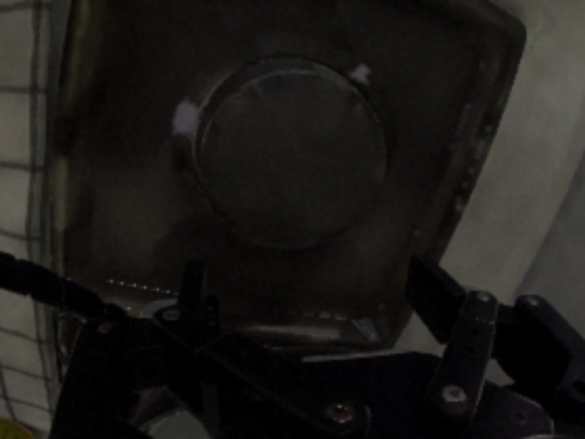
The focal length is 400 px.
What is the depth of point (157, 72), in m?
0.180
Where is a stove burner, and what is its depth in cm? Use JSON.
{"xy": [281, 162], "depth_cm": 17.2}
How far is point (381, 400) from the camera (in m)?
0.081
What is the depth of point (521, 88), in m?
0.172
